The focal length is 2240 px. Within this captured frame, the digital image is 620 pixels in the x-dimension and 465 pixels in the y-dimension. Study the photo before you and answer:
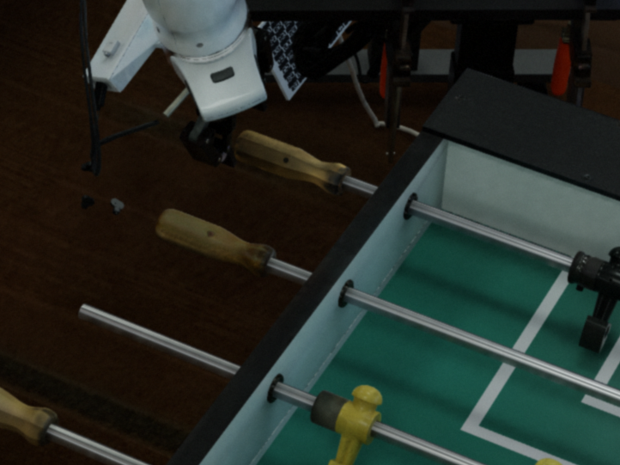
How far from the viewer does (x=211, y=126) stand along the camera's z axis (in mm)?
2194

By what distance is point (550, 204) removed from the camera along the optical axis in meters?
2.340

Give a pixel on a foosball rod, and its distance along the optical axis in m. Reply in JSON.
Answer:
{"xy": [588, 270], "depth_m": 2.225}

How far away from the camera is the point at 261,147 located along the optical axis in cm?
234.0

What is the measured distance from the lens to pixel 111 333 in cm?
329.3

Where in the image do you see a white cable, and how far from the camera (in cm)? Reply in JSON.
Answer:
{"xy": [365, 102], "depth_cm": 359.4}

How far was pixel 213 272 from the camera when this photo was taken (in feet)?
11.153

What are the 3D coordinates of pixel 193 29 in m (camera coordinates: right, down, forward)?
(-0.104, -0.181, 2.005)

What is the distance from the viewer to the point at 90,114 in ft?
6.729

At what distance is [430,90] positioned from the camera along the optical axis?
3.750 m

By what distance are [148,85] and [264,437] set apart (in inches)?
65.80

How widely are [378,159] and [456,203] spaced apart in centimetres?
121.4

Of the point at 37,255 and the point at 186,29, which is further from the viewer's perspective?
the point at 37,255

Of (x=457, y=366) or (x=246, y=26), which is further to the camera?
(x=457, y=366)

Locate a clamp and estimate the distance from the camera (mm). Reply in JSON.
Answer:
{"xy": [397, 50], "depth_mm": 2544}

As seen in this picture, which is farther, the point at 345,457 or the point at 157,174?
the point at 157,174

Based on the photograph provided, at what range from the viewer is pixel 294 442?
7.075ft

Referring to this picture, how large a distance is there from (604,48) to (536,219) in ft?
5.084

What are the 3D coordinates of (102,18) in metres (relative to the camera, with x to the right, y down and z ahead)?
(-0.357, -0.368, 3.854)

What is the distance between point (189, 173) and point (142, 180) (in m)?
0.077
